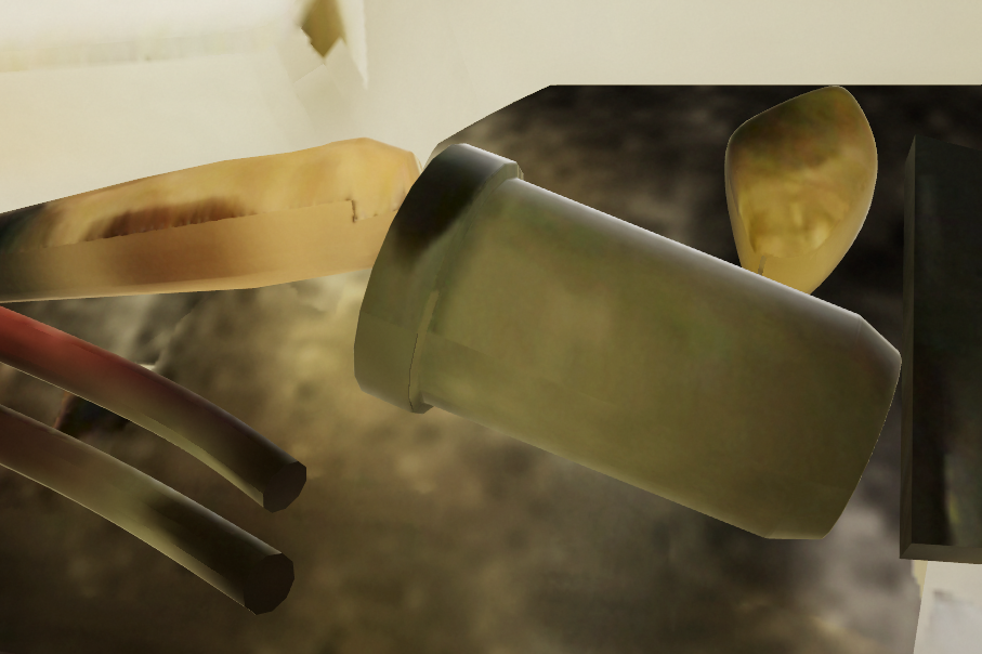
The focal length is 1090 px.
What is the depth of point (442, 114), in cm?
28.3
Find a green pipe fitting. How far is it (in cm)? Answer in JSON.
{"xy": [684, 413], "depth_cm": 19.3}
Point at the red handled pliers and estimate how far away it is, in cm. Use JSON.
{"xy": [147, 506], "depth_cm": 23.3}
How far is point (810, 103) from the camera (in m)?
0.232
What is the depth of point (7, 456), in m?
0.254
